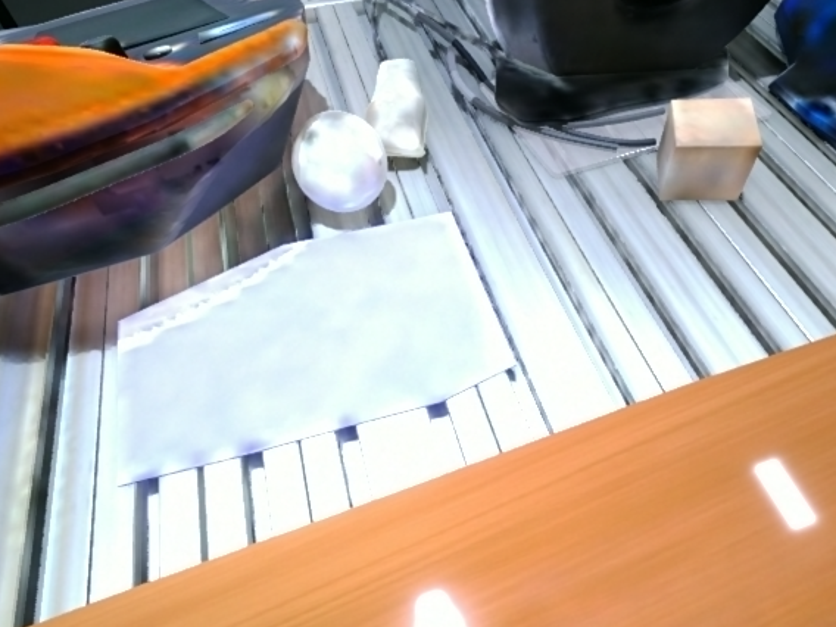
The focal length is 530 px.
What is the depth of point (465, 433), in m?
0.253
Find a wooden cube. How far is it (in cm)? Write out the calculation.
Pixel: (716, 142)
Edges: (657, 148), (762, 148)
Apparent size = 762 - 657 = 105 px
True size: about 6.4 cm
Distance from the camera = focal length * true size / apparent size = 530 * 6.4 / 105 = 32.3 cm
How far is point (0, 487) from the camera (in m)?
0.238
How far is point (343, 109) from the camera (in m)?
0.415
